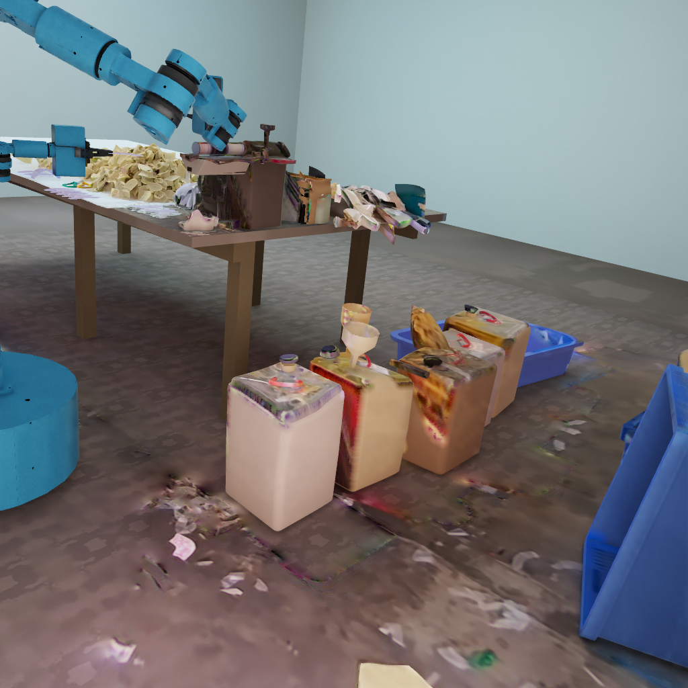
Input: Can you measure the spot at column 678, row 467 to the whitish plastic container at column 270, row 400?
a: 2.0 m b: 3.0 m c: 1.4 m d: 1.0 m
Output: d: 1.0 m
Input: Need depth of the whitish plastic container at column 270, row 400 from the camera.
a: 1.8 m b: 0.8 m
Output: a: 1.8 m
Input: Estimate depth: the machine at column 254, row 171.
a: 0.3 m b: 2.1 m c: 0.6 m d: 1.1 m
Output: b: 2.1 m
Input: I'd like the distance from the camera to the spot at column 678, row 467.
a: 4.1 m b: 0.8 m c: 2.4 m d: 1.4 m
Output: d: 1.4 m
